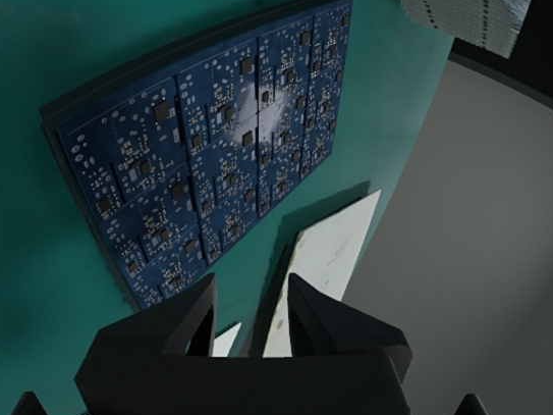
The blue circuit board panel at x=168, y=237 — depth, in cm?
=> About 17.3 cm.
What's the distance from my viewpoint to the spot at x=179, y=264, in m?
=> About 0.192 m.
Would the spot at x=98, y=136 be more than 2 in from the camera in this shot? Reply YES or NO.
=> YES.
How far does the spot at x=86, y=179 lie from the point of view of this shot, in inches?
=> About 4.6 in.
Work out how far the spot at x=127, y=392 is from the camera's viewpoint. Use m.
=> About 0.064 m.
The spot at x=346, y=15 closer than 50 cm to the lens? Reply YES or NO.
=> YES.
